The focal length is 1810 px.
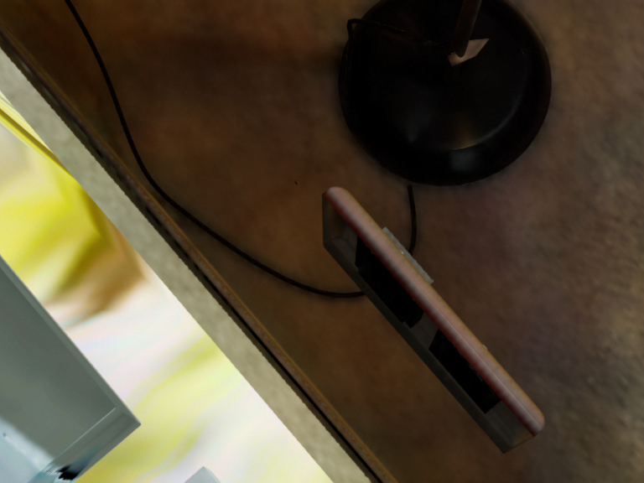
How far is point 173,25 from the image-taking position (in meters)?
1.97

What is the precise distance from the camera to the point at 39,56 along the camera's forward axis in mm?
1965

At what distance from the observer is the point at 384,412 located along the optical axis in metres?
1.90

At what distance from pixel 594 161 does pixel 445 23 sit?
0.719 ft

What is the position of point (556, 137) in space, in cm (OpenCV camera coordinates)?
(25.3, -11.2, 194.9)

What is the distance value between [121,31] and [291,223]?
0.28m

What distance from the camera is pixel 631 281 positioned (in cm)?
192.2

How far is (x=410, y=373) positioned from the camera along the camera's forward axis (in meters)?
1.91

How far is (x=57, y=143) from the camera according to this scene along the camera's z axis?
194.9 cm

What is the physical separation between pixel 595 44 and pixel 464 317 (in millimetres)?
333

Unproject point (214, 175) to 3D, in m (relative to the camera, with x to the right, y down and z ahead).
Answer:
(-0.116, -0.071, 1.943)

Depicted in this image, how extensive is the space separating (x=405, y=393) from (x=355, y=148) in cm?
27.0

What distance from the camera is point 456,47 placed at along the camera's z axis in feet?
5.86

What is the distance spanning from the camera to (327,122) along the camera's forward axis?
1952 millimetres
